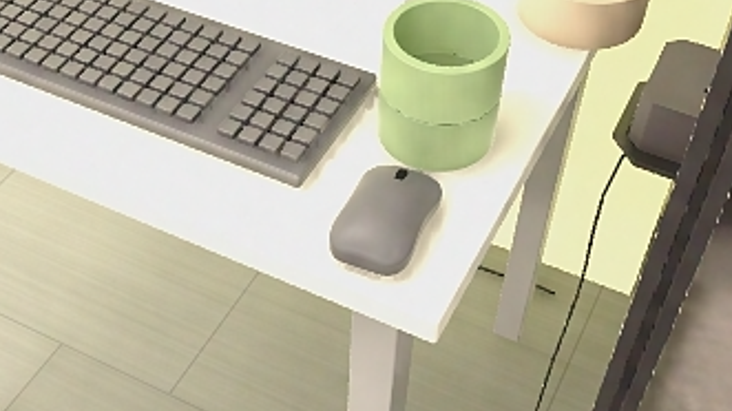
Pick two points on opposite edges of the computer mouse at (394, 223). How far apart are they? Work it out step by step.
Actual size ~ 5.8 cm
Endpoints: (348, 199), (419, 237)
Apparent size = sqrt((419 - 348)**2 + (237 - 199)**2) = 81 px
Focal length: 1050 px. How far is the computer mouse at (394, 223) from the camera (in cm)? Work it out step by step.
Distance = focal length * actual size / apparent size = 1050 * 5.8 / 81 = 75.2 cm
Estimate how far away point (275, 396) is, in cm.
153.4
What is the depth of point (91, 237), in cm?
174.5
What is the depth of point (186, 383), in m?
1.55
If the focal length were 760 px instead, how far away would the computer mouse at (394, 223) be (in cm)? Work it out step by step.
Distance = focal length * actual size / apparent size = 760 * 5.8 / 81 = 54.4 cm
